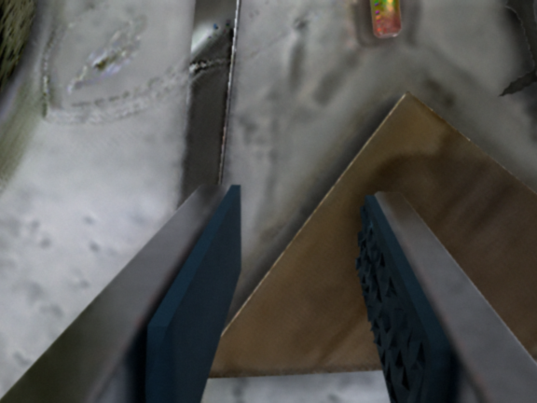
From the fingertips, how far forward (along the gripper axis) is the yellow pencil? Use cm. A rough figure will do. Approx. 4 cm
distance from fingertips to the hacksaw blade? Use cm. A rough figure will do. Approx. 5 cm
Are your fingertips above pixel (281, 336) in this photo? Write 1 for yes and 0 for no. 1
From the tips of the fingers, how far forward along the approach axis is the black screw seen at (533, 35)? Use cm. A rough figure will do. Approx. 3 cm
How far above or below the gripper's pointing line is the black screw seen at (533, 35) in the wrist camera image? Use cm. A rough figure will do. Up: 4 cm
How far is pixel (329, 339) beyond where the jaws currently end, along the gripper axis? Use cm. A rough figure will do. Approx. 1 cm
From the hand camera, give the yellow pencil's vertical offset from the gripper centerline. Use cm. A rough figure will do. Up: 5 cm
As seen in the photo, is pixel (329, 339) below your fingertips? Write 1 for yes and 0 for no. 1
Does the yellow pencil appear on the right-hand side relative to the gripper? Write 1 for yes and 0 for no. 1
